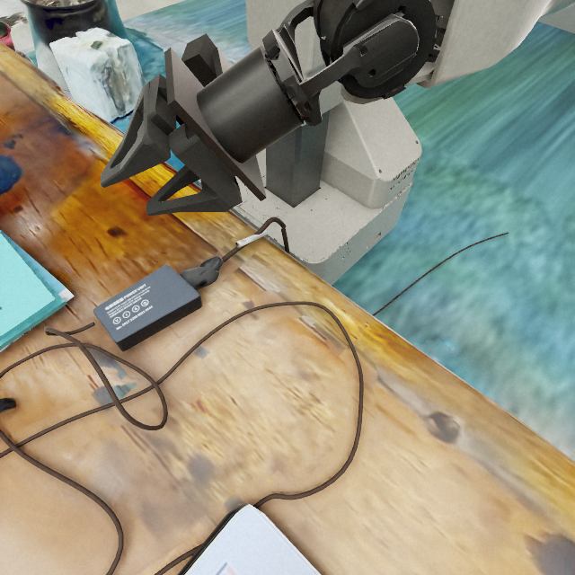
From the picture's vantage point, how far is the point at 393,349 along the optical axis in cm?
38.6

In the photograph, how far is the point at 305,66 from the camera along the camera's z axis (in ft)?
2.47

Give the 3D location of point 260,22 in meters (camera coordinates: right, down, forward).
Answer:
(-0.053, -0.529, 0.766)

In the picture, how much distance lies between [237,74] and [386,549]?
0.36 metres

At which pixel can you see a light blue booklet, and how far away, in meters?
[39,269], 0.418 meters

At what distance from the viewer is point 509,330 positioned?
3.925ft

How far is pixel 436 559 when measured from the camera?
0.30 metres

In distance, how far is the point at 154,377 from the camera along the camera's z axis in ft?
1.21

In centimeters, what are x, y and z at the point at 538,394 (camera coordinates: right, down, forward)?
(71.1, 30.4, 108.3)

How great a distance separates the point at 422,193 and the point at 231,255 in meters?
1.30

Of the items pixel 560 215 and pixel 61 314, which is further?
pixel 560 215

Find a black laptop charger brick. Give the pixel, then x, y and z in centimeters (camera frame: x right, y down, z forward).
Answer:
(165, 292), at (-12.3, 0.5, 38.7)

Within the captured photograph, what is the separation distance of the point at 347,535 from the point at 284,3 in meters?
0.82

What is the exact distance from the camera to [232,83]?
0.25 meters

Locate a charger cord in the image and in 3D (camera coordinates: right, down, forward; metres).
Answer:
(321, 487), at (0.028, 0.165, 0.317)

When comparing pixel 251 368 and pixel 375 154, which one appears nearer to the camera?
pixel 251 368

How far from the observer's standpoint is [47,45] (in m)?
1.71

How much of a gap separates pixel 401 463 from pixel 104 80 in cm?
179.1

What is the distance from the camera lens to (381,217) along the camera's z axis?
1.15 metres

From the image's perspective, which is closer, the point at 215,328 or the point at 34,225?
the point at 215,328
